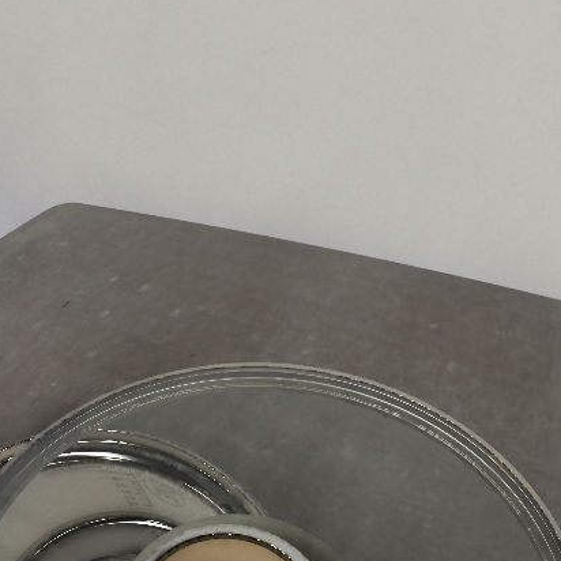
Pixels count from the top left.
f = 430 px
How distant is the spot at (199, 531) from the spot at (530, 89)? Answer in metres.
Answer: about 0.544 metres
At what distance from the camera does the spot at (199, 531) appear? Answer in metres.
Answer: about 0.084 metres
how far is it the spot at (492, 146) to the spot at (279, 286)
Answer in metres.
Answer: about 0.339 metres
